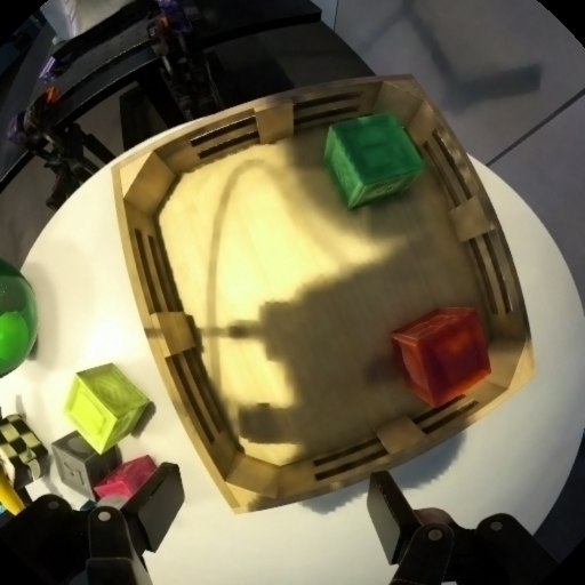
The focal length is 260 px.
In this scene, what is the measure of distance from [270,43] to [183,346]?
169.6 cm

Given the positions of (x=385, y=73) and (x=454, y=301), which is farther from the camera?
(x=385, y=73)

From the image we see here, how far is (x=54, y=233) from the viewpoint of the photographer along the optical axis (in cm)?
21.7

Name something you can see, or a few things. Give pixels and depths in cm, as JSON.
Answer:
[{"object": "yellow-green cube", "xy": [107, 414], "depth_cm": 15.7}, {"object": "wooden box", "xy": [307, 297], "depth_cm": 20.6}, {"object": "green cube", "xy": [382, 161], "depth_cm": 15.9}]

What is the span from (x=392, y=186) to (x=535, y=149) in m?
0.80

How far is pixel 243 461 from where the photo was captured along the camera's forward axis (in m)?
0.19

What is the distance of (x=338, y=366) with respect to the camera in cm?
20.3

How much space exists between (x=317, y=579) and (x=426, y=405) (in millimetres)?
289

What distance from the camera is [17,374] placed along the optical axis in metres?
0.21

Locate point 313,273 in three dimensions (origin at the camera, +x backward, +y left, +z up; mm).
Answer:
(-207, -17, 15)

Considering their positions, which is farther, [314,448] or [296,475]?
[314,448]

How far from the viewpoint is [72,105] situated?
7.52 inches

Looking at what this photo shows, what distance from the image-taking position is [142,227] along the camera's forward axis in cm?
18.5

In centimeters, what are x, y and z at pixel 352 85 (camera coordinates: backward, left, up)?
(-16.7, -5.0, 17.3)

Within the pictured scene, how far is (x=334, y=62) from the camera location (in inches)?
40.03

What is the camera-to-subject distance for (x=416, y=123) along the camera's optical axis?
0.642ft

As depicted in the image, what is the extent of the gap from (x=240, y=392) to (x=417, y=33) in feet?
4.22

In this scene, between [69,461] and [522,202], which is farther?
[522,202]
